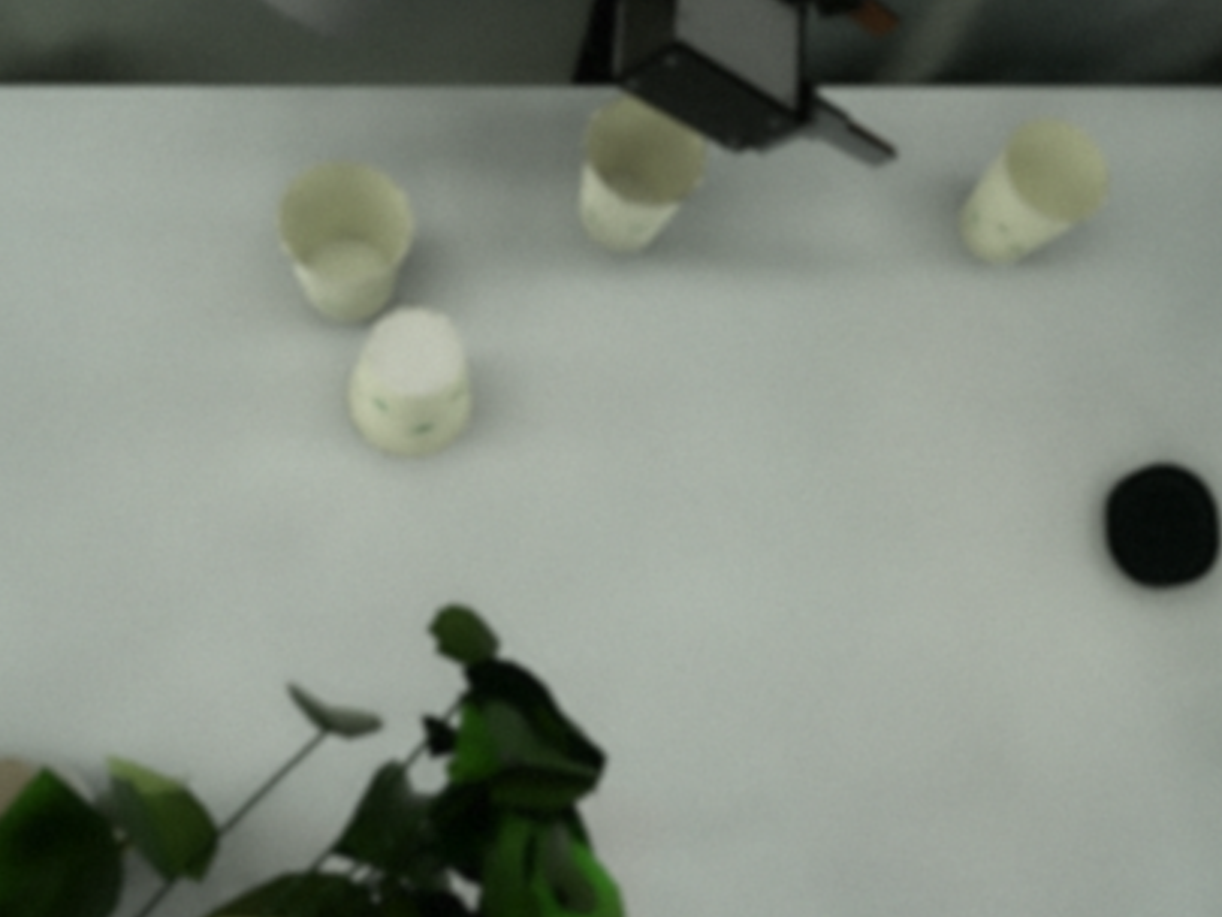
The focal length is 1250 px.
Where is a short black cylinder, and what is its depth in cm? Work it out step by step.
Pixel: (1175, 532)
Endpoints: (1163, 462), (1163, 590)
Apparent size = 590 - 462 = 128 px
Physical size: about 8.5 cm
Depth = focal length * physical size / apparent size = 1250 * 8.5 / 128 = 83.0 cm
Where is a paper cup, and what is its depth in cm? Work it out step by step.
Pixel: (1000, 221)
Endpoints: (959, 222), (1098, 147)
Apparent size = sqrt((1098 - 959)^2 + (222 - 147)^2) = 158 px
Physical size: about 9.9 cm
Depth = focal length * physical size / apparent size = 1250 * 9.9 / 158 = 78.3 cm
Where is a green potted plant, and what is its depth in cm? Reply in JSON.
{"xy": [535, 852], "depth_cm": 50.5}
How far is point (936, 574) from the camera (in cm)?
80.3
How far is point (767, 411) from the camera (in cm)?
80.5
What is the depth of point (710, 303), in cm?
81.4
